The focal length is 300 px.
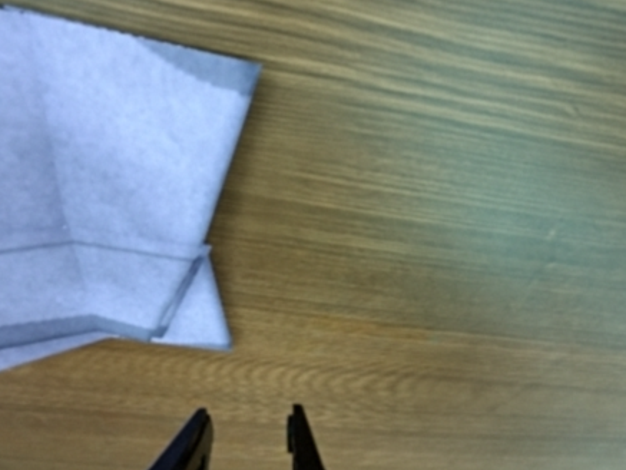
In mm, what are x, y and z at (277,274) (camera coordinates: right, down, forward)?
(-21, 23, 164)

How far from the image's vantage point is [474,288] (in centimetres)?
18.1

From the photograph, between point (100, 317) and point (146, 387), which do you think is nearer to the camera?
point (100, 317)

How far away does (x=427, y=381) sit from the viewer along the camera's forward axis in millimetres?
237

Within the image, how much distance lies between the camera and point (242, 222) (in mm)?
144

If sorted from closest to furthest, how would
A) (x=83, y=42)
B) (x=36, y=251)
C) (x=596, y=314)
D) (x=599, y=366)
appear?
(x=83, y=42) < (x=36, y=251) < (x=596, y=314) < (x=599, y=366)

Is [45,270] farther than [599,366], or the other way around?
[599,366]

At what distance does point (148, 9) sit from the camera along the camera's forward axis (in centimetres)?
9.8

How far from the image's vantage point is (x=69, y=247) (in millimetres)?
123

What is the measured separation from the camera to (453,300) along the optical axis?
0.607ft

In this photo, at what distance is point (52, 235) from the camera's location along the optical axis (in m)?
0.118

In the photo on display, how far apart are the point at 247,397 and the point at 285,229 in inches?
6.68

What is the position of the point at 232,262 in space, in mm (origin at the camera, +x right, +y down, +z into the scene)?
(-45, 16, 157)

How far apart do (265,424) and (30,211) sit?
0.253 metres

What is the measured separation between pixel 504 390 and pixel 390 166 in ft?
0.763

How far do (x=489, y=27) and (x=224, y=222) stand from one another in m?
0.125

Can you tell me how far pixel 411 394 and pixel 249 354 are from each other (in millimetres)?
143

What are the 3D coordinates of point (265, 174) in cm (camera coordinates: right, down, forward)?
(-2.2, -2.6, 13.2)

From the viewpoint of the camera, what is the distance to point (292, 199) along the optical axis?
14.0 centimetres

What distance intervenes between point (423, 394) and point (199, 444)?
0.212 meters

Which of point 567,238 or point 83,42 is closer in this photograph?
point 83,42

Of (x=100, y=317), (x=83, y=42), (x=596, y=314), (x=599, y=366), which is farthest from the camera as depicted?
(x=599, y=366)

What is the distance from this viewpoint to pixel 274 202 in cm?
14.0
